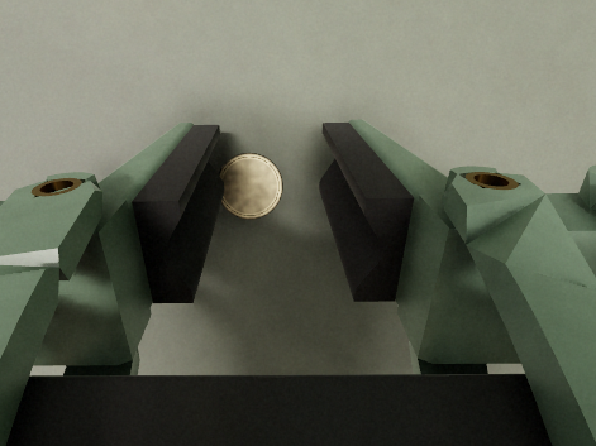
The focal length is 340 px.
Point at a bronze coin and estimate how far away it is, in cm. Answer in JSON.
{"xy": [256, 200], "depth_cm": 11.6}
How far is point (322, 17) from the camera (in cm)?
11.2
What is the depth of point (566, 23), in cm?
11.1
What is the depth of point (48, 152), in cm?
11.7
